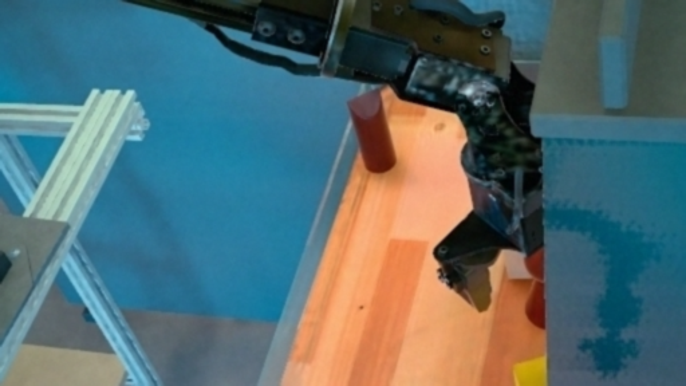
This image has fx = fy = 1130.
Q1. Which is further off, the spot at (544, 54) or the spot at (413, 110)?
A1. That would be the spot at (413, 110).

Q2. Which of these two is further from the camera: the dark red cylinder at pixel (373, 127), the spot at (0, 164)?
A2. That's the spot at (0, 164).

Q3. I'd like to know which is nearer the camera: the spot at (90, 106) or the spot at (670, 51).
A3. The spot at (670, 51) is closer to the camera.

Q4. From where this photo was taken, how far away is the spot at (492, 74), in inches?
A4. Roughly 21.6 inches.

Q5. How far do you reckon the spot at (413, 110) is from the dark red cylinder at pixel (373, 127), in inches?
A5. They're about 3.5 inches apart.

Q6. More than 20 inches between the camera and the spot at (24, 259)?
A6. Yes.

